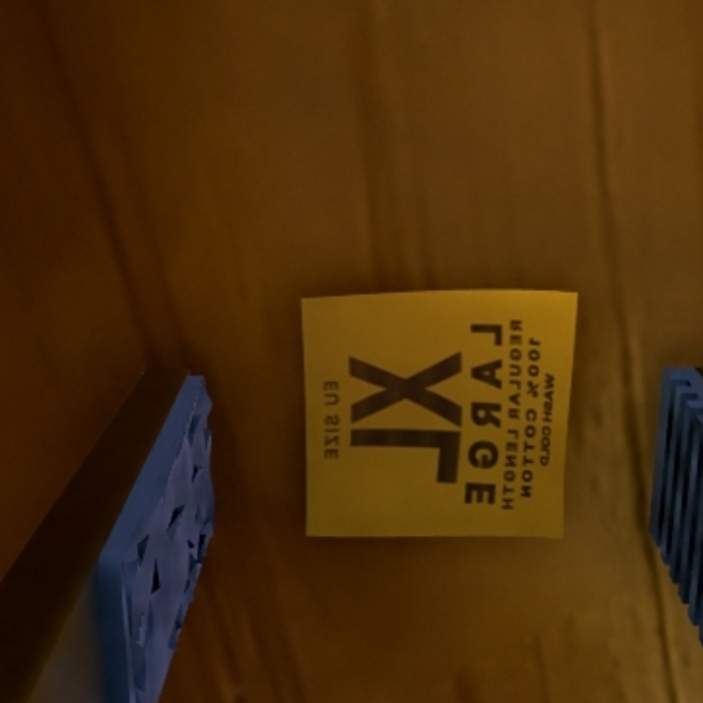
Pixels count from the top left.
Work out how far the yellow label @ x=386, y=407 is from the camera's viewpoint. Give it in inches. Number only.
5.5
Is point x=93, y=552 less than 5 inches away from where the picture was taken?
yes
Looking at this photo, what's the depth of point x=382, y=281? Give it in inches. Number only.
5.3
